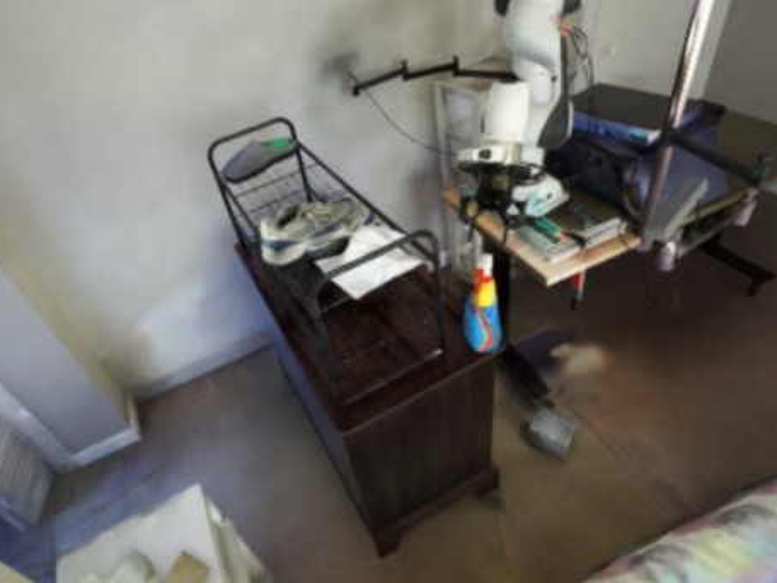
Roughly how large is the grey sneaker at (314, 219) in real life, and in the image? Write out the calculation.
True size ≈ 25.5 cm
Endpoints: (260, 247), (352, 201)
Apparent size = √((352 − 260)² + (247 − 201)²) = 103 px
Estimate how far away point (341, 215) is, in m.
1.153
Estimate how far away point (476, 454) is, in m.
1.557
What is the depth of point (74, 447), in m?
2.073
